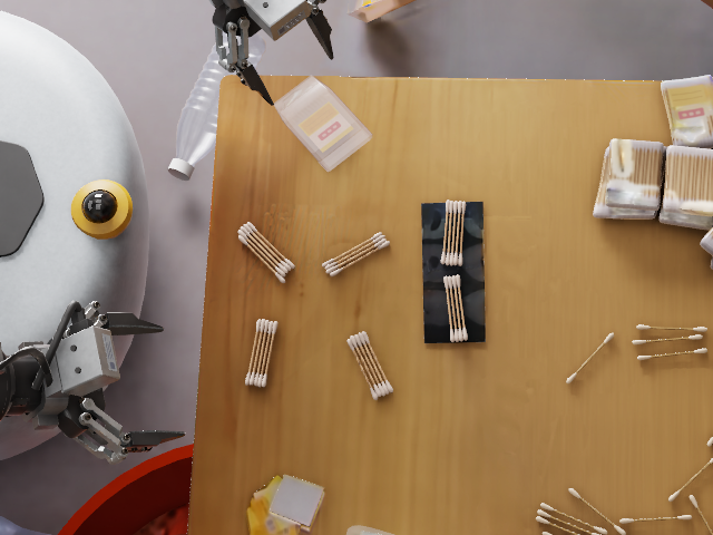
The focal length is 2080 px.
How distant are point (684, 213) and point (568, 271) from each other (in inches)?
5.05

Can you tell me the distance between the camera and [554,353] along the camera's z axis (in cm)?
204.5

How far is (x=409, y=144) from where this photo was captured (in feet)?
6.97

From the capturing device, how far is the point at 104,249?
2.38 metres

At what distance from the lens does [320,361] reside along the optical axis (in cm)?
205.4

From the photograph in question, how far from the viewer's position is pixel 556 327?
2.05m

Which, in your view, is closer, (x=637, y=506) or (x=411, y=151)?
(x=637, y=506)

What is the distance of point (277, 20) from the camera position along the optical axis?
6.495 ft

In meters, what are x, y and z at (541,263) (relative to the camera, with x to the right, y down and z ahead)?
(0.185, -0.004, 2.076)

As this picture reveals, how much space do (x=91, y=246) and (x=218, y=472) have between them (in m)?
0.46

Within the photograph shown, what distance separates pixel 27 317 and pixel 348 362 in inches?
18.73

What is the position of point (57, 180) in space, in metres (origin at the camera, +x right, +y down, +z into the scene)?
(-0.347, -0.101, 2.405)

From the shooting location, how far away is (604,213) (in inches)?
81.71

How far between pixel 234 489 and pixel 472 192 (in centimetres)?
38.6

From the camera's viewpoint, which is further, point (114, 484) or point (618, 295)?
point (114, 484)

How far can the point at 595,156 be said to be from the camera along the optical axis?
83.11 inches

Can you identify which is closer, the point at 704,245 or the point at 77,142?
the point at 704,245
